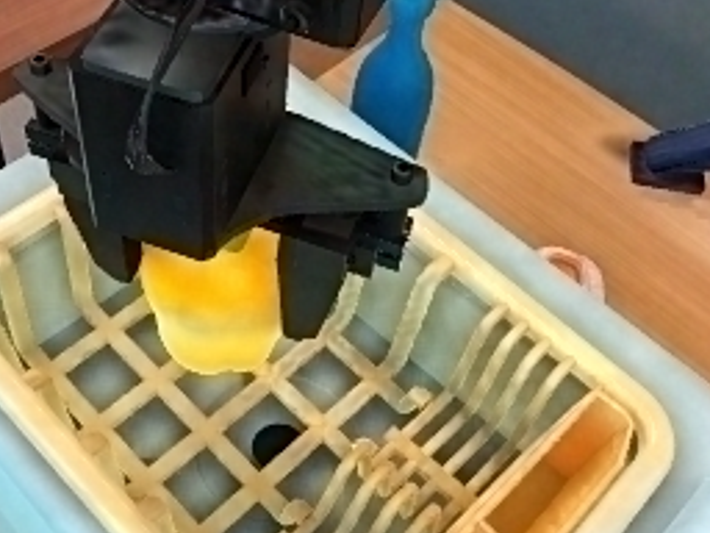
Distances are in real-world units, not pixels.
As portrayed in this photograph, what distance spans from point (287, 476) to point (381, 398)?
0.04 metres

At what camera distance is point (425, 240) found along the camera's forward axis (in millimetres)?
300

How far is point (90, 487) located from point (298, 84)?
0.16 m

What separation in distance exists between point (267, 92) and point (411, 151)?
0.638 ft

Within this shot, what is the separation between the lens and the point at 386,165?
0.713 feet

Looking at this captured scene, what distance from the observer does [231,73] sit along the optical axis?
0.17 meters

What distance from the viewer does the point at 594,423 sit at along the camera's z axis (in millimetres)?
282

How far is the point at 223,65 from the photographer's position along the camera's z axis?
168mm

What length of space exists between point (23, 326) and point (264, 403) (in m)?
0.08

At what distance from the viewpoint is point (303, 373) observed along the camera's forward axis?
33.7 centimetres

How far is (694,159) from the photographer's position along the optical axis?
1.405 feet

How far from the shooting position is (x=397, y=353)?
32.4 centimetres

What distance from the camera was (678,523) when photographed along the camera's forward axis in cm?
26.0

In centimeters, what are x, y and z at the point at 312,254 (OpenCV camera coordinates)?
(-1.0, -0.3, 22.5)

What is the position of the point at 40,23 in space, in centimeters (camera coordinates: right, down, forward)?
(-16.7, -12.8, 49.5)

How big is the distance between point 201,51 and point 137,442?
17.9cm

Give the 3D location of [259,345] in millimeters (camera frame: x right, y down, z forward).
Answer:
(-27, 21, 268)
